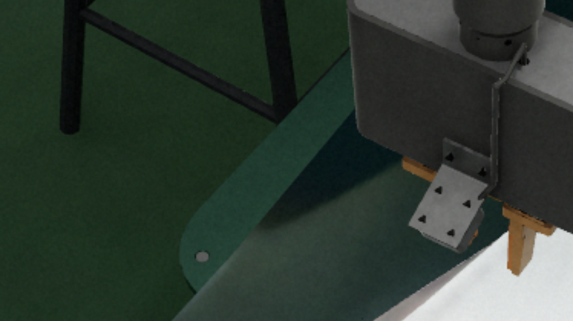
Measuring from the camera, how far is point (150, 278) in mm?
2316

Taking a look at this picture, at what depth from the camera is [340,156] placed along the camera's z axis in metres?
1.412

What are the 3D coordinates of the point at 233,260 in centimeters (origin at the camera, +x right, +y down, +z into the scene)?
(-3.0, 5.7, 137.0)

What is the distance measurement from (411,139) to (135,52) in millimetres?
1372

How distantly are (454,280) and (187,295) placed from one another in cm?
103.5

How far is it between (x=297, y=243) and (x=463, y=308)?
0.138 m

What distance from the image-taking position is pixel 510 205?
44.90 inches

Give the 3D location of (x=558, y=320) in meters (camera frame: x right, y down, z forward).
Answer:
(0.143, 0.084, 1.261)

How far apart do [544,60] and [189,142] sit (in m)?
1.354

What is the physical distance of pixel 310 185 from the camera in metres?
1.400

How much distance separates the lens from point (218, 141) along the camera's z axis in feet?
7.935

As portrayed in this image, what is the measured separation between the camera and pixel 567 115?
41.98 inches

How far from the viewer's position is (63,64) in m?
2.367

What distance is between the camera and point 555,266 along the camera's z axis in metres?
1.286

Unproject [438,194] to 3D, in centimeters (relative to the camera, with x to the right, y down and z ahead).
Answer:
(7.2, 1.6, 113.8)

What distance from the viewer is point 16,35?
8.302 ft
